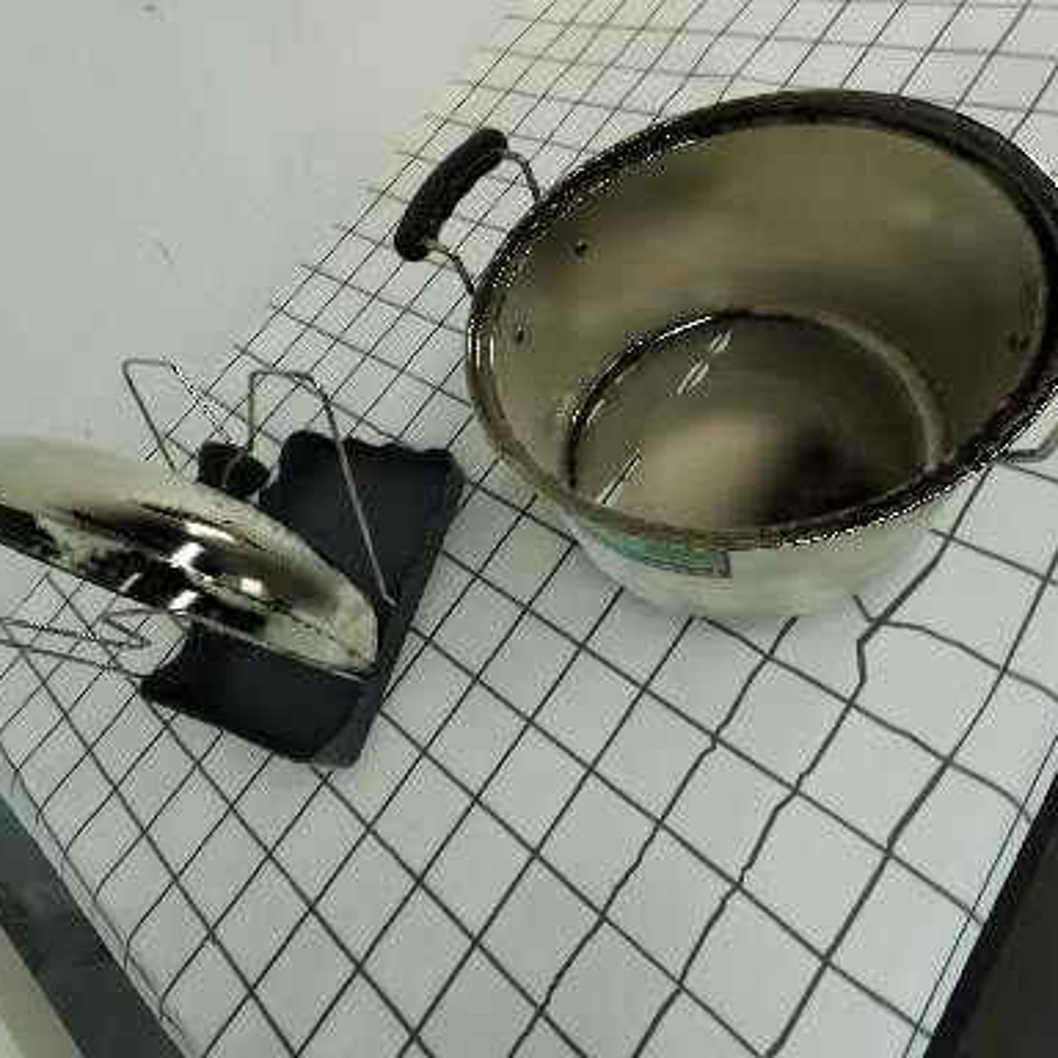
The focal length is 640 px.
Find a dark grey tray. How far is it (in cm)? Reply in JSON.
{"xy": [406, 489], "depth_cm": 42.4}
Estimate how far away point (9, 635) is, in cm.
48.9
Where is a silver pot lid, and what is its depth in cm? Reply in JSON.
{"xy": [89, 502], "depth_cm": 21.5}
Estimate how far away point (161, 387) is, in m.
0.52
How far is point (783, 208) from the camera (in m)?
0.33
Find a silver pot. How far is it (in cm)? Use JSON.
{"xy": [921, 312], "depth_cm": 31.7}
